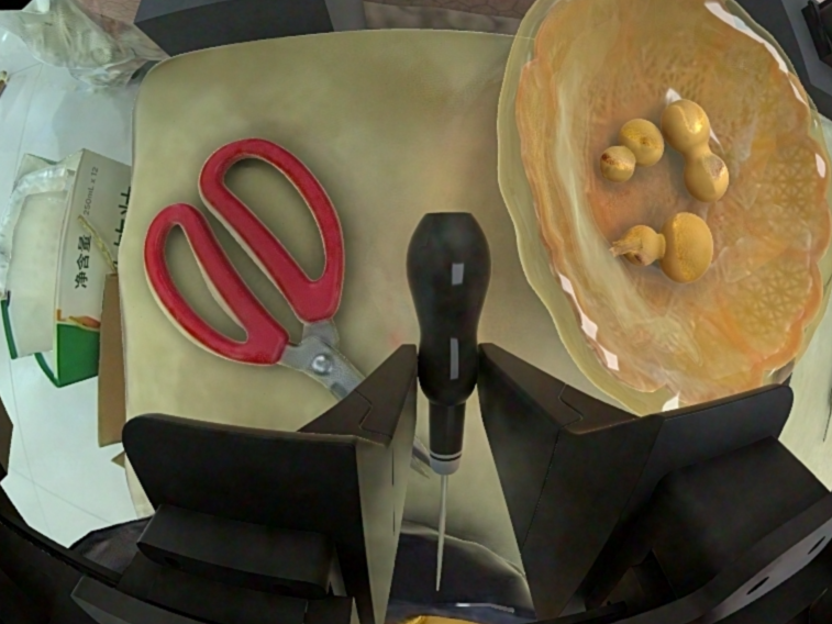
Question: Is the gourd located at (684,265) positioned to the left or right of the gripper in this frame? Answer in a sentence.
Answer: For the gourd located at (684,265), it's right.

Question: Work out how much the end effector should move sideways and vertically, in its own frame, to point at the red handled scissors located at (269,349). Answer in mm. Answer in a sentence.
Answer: Shift 74 mm to the left and 32 mm down.

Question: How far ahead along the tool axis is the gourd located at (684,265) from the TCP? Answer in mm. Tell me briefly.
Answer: 53 mm.

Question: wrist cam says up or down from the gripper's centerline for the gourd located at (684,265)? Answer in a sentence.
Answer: It's up.

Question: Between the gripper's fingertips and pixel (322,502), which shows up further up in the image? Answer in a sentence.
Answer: The gripper's fingertips are further up in the image.

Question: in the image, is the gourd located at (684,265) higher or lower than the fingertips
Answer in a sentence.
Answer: In the image, the gourd located at (684,265) appears higher than the fingertips.

